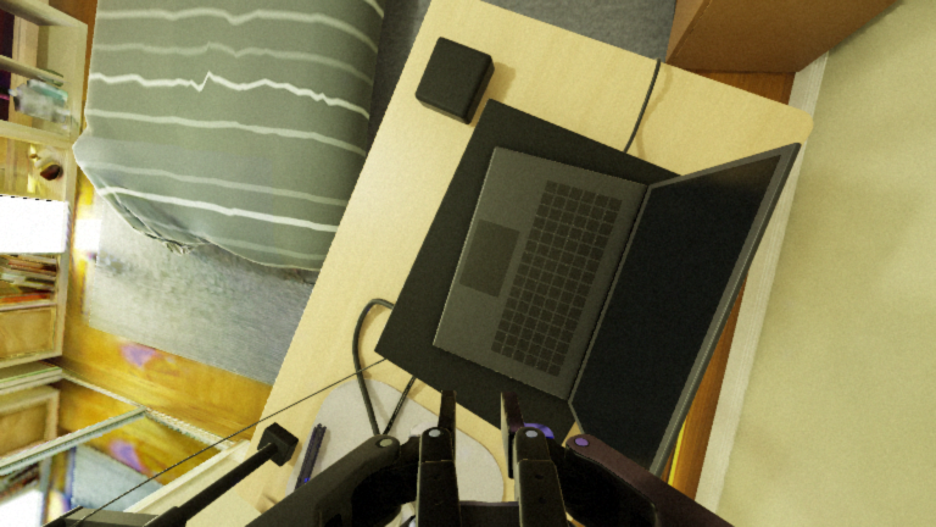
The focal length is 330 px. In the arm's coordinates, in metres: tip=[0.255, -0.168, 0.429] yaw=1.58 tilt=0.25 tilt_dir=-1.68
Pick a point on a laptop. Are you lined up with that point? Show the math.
Laptop: at (664, 356)
Where the gripper would land: (526, 306)
Gap right in the picture ~ 0.139 m
Gap up in the picture ~ -0.012 m
Picture right, in the arm's axes = (cos(yaw), sin(yaw)) = (cos(1.58), sin(1.58)) = (-0.009, 1.000)
Picture up, in the arm's axes = (-sin(yaw), cos(yaw)) = (-1.000, -0.009)
Move = gap right * picture right + gap up * picture up = 0.139 * (-0.009, 1.000) + (-0.012) * (-1.000, -0.009) = (0.011, 0.139) m
New position = tip + move = (0.255, -0.168) + (0.011, 0.139) = (0.266, -0.029) m
Length of the move = sqrt(0.011**2 + 0.139**2) = 0.139 m
Lined up (within 0.02 m)? 0.139 >= 0.02, so no
